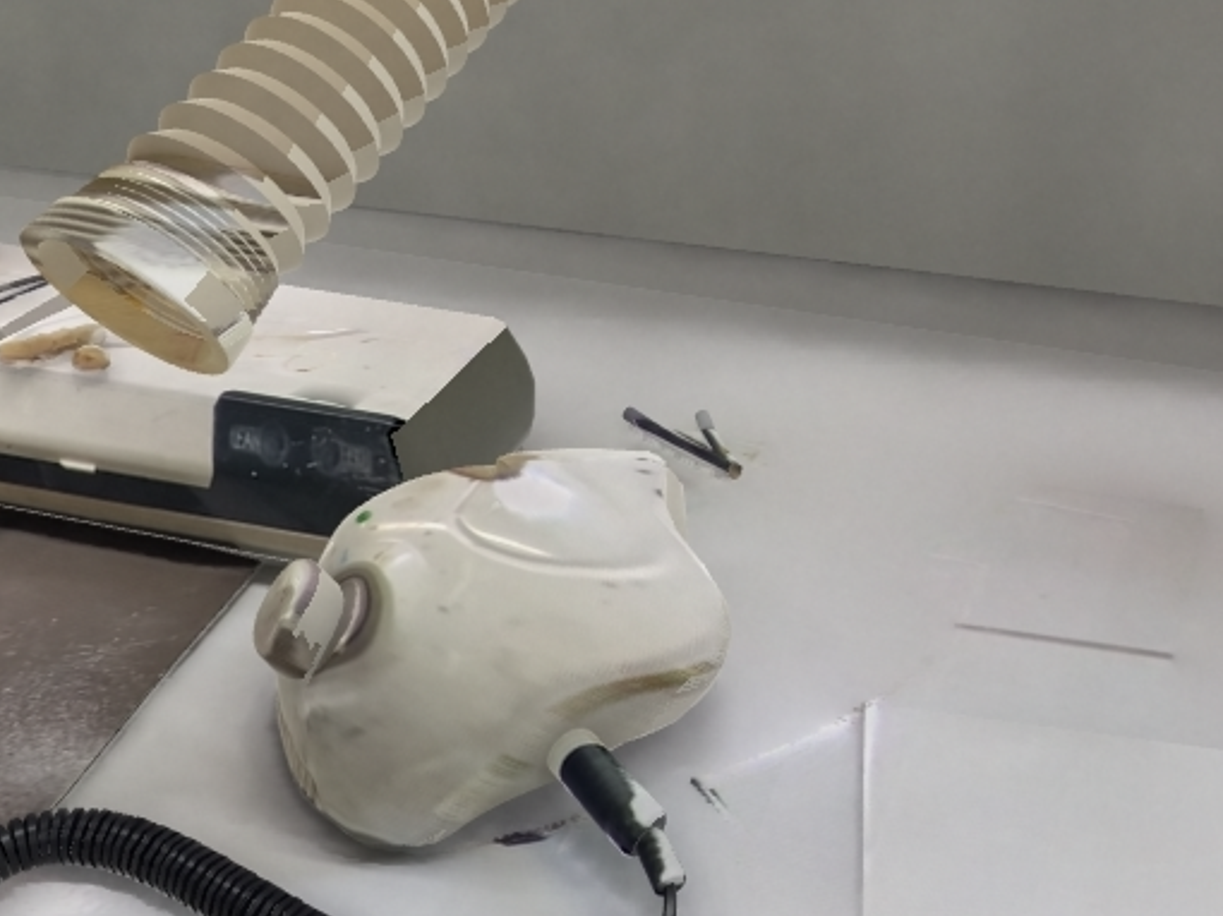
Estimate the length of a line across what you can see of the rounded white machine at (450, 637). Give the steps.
Real span: about 14.5 cm
Endpoints: (261, 603), (711, 684)
Span in the image = sqrt((711 - 261)^2 + (684 - 603)^2) = 457 px
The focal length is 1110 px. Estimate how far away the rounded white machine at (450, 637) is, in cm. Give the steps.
Depth = focal length * real span / span in the image = 1110 * 14.5 / 457 = 35.2 cm
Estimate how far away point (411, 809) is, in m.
0.333
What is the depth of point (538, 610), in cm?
35.6
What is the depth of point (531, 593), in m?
0.358
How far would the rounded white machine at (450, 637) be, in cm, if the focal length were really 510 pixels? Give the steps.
Depth = focal length * real span / span in the image = 510 * 14.5 / 457 = 16.2 cm
